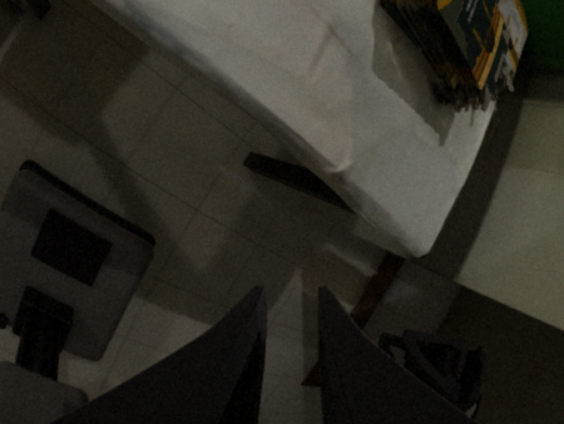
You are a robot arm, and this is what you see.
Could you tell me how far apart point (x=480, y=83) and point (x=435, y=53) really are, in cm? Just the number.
8.5
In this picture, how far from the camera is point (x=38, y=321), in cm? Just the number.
59.9
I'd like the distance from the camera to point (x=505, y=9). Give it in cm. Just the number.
43.3
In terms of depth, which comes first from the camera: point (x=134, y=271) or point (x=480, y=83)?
point (x=480, y=83)
